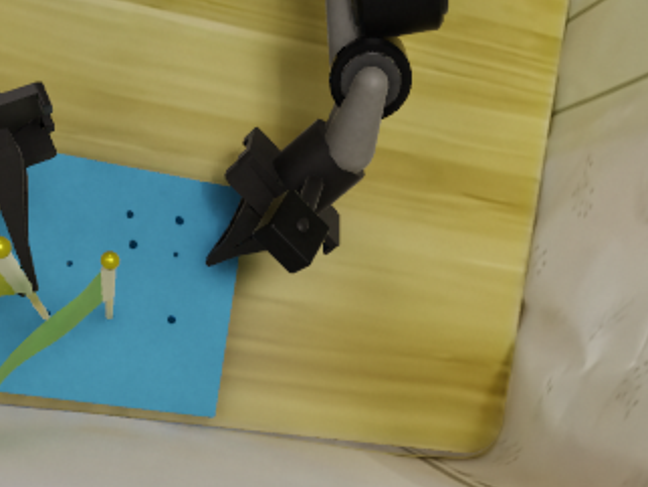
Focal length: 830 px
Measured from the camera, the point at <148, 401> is 66.6 centimetres away.
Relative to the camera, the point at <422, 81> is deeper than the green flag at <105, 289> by 31.4 centimetres.
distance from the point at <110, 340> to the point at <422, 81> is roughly 37.5 centimetres
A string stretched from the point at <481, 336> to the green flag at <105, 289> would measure 41.2 centimetres.
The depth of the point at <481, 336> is 78.6 centimetres.
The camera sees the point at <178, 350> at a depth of 67.9 centimetres.
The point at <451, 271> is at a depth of 78.5 centimetres.
